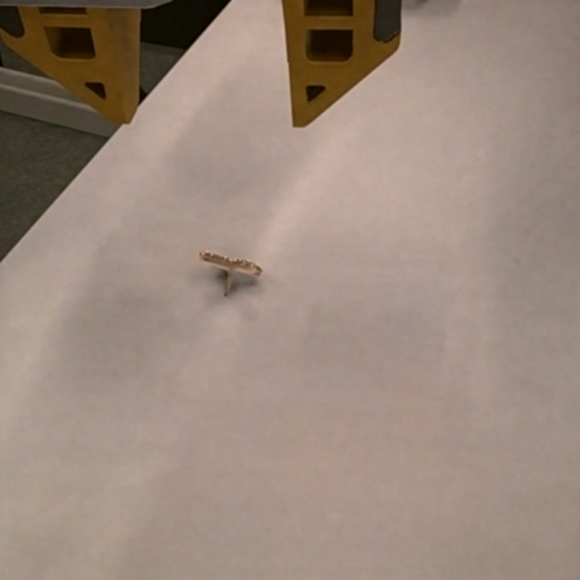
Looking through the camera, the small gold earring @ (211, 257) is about 28.1 cm away.
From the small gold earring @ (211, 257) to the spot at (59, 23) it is 7.0 cm.
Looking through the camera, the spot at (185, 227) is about 30.7 cm away.
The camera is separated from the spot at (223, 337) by 27.4 cm.
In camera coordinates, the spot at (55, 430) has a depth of 25.1 cm.
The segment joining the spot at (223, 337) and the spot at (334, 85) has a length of 6.8 cm.
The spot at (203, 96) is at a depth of 35.8 cm.
